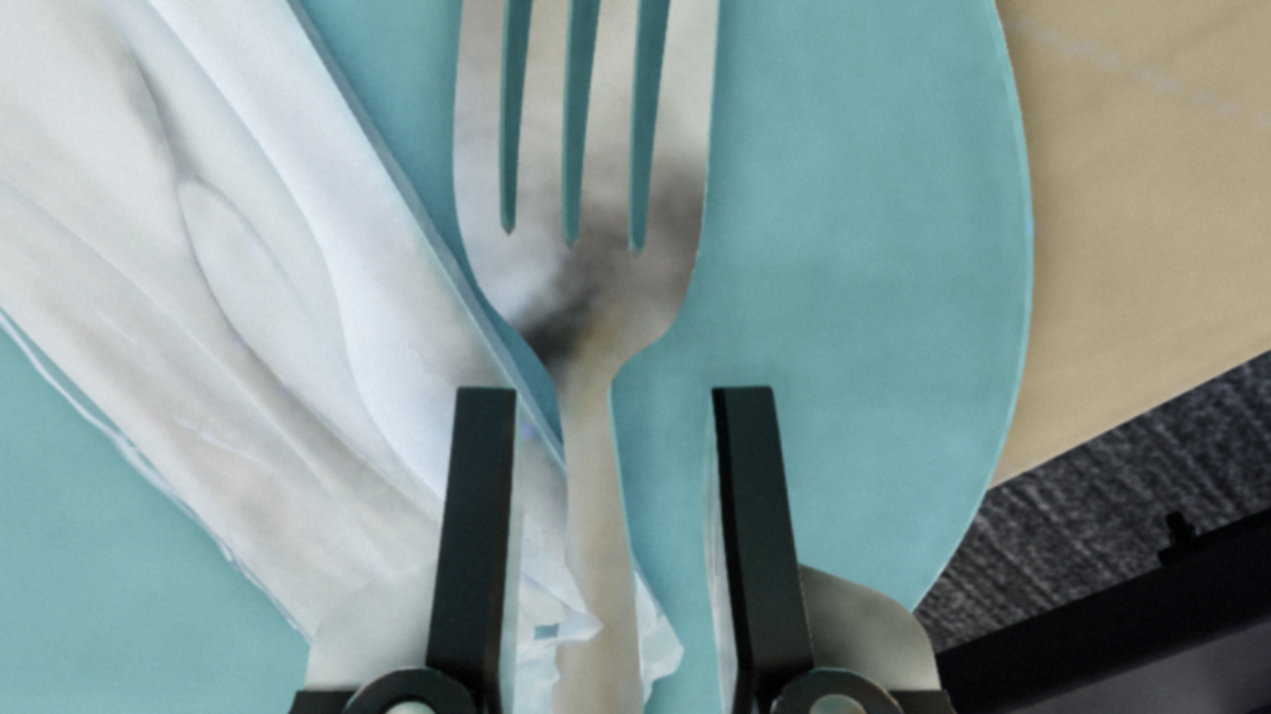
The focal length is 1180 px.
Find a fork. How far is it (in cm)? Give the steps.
Location: (568, 302)
Opposite edges: (458, 222), (701, 238)
Size in pixels = sqrt((701 - 458)^2 + (238 - 222)^2) = 244 px
True size ≈ 2.4 cm
Depth = focal length * true size / size in pixels = 1180 * 2.4 / 244 = 11.6 cm
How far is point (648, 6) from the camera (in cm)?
11.8
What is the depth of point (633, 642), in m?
0.180
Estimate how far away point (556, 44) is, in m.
0.101
